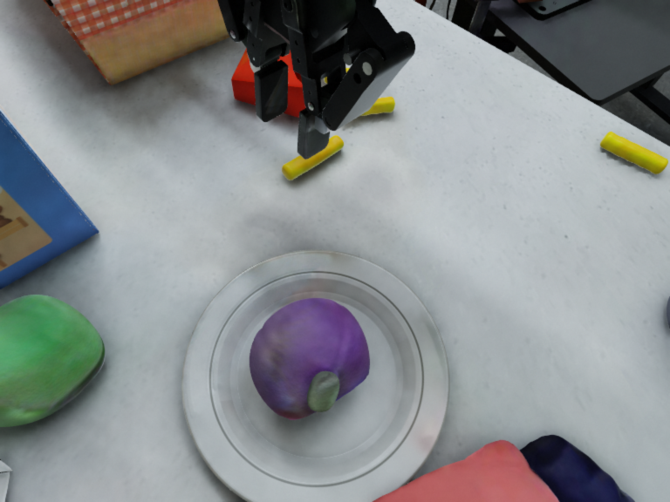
Input: What's the depth of the yellow french fry at (x=639, y=157) in this frame?
A. 21.8 in
B. 15.0 in
C. 10.4 in
Output: B.
Input: How far into the scene is point (x=375, y=117), counting from the camera?
A. 7.9 in
B. 15.7 in
Output: B.
Input: Compare point (x=656, y=65) with point (x=292, y=27): which one is closer to the camera?
A. point (x=656, y=65)
B. point (x=292, y=27)
Output: B.
Input: Tell me if the purple toy vegetable at (x=330, y=340) is nearer to the camera than 20 in.
A. Yes
B. No
Output: A.
Input: For this image, determine the depth of point (x=550, y=449).
A. 3.3 in
B. 1.8 in
C. 6.0 in
D. 10.8 in
Output: D.
Input: Say which is nearer to the lens: point (x=172, y=345) or point (x=444, y=483).
A. point (x=444, y=483)
B. point (x=172, y=345)
Output: A.
